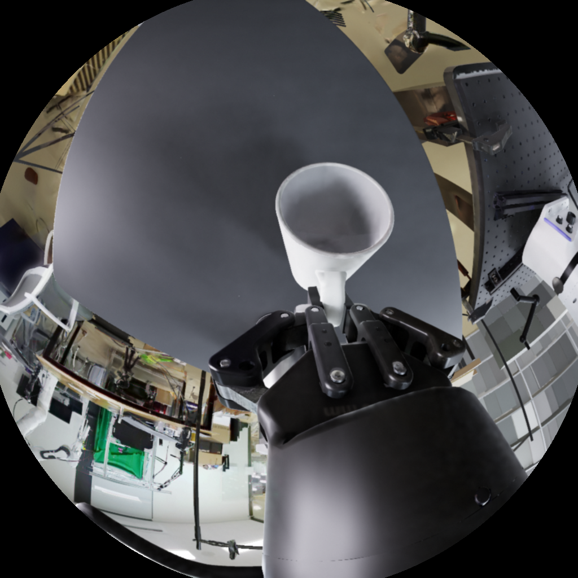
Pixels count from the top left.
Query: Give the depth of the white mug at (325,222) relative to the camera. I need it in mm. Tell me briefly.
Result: It's roughly 216 mm from the lens.
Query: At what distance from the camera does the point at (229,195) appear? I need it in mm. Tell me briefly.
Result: The camera is 226 mm from the point at (229,195).
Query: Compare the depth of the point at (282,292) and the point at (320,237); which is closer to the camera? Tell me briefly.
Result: It's the point at (320,237).
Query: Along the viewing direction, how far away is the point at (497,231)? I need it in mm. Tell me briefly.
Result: Roughly 259 mm from the viewpoint.
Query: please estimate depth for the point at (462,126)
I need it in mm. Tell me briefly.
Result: About 165 mm.
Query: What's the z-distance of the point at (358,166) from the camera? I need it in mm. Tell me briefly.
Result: About 207 mm.
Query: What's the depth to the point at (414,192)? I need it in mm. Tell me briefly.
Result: Depth: 226 mm.
